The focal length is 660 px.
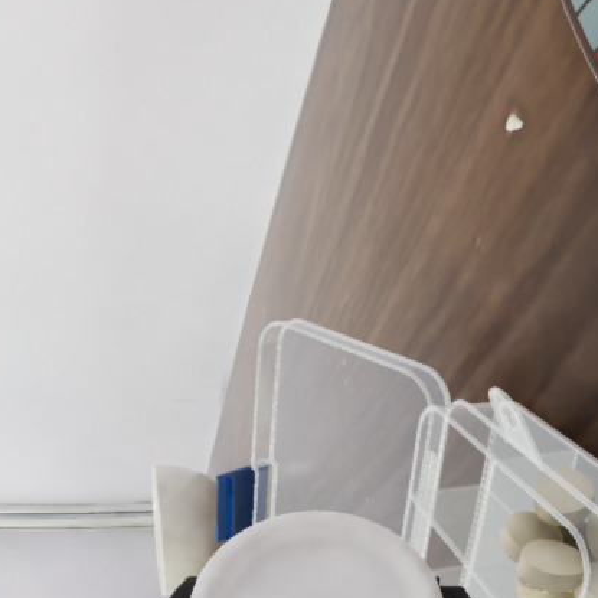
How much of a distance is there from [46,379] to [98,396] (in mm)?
59

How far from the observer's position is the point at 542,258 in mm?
134

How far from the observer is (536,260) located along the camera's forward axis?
13.6cm

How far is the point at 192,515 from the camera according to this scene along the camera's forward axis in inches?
19.32

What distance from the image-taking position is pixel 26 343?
53.1 cm

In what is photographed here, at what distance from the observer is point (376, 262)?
0.745ft

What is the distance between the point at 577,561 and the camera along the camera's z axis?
0.320ft

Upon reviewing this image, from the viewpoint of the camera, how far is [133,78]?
0.346 metres

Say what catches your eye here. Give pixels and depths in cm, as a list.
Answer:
- large cream tablet (548, 567): 9.6 cm

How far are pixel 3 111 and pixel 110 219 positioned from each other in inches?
4.39

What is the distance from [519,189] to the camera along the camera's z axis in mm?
142

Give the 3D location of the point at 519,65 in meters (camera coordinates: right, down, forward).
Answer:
(0.051, -0.055, 0.140)

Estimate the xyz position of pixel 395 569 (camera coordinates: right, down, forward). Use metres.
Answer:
(0.012, 0.035, 0.080)
